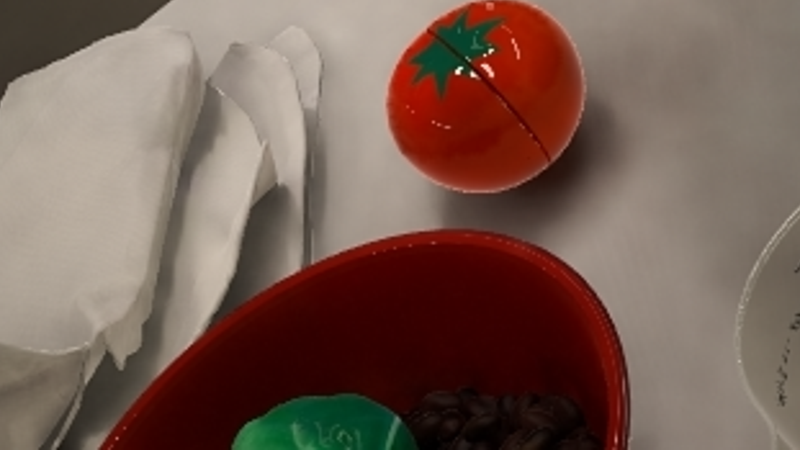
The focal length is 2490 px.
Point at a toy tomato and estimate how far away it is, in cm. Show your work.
Pixel: (461, 111)
Edge pixels: (414, 169), (560, 23)
Apparent size = sqrt((560 - 414)^2 + (169 - 23)^2) = 206 px
Real size ≈ 5.9 cm
Depth = focal length * real size / apparent size = 2490 * 5.9 / 206 = 71.3 cm
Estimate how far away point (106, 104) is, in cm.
79.6
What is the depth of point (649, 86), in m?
0.727
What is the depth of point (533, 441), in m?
0.601
